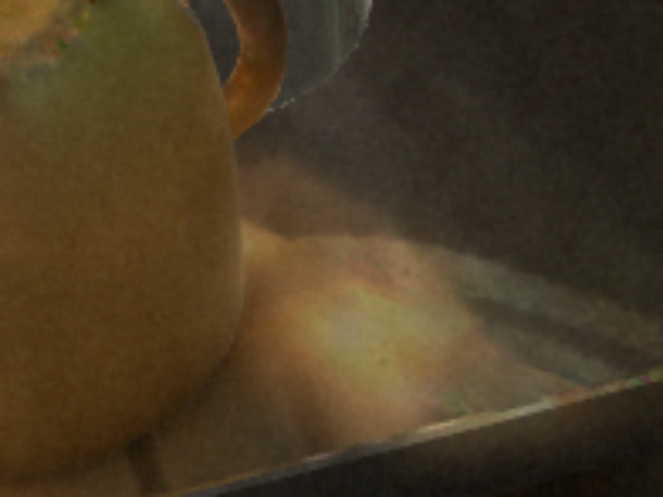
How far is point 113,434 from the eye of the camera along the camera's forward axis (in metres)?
0.702

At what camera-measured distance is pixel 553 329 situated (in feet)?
2.378

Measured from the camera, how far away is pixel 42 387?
0.686 meters

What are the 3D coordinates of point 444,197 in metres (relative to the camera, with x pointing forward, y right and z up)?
(0.744, 0.022, 0.010)

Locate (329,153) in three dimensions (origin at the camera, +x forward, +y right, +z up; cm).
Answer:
(75.0, 0.0, 1.8)

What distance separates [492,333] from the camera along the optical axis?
2.376 feet

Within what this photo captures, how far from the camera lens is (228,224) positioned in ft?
2.308

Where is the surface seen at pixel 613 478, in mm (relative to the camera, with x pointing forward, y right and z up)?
(746, 54, -44)

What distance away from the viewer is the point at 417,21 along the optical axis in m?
0.770

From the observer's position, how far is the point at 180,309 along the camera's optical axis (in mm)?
695

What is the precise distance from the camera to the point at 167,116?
674 millimetres

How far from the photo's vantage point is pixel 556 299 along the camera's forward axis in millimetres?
729
